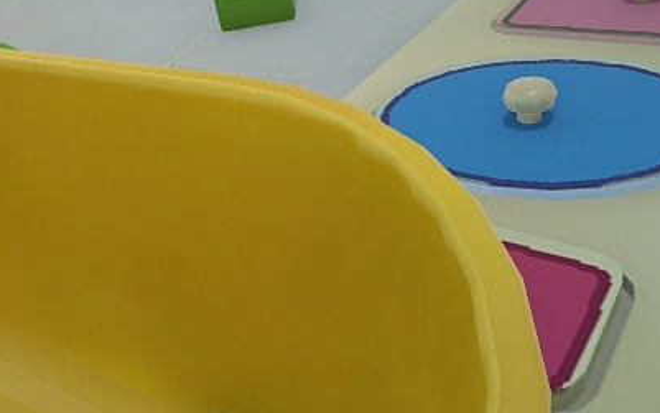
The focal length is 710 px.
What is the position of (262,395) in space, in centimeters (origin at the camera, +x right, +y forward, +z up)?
(-1.0, 10.0, -2.7)

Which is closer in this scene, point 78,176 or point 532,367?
point 532,367

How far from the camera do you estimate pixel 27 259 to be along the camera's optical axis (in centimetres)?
12.2

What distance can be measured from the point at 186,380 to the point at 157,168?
0.04 m

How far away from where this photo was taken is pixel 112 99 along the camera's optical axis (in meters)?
0.09

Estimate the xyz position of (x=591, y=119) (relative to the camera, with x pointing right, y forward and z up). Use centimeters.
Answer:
(5.8, 16.5, 1.9)

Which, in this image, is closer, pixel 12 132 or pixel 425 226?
pixel 425 226

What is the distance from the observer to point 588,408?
4.15 inches

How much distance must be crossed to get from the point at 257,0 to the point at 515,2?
92mm

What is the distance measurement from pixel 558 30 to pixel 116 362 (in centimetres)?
15.2

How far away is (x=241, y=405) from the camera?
0.343ft

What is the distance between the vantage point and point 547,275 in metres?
0.13

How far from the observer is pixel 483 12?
0.756 feet

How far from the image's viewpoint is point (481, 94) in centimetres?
18.2

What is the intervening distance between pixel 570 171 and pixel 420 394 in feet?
0.32

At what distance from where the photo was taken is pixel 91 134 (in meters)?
0.10

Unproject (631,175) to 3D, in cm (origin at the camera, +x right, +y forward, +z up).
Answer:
(5.8, 14.6, 0.6)

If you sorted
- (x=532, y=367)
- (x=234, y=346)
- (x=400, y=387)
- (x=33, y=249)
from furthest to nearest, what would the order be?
(x=33, y=249) → (x=234, y=346) → (x=400, y=387) → (x=532, y=367)

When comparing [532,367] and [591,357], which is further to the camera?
[591,357]

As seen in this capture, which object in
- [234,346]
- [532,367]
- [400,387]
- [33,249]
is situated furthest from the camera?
[33,249]

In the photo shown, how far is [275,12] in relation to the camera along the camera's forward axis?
26.6 cm
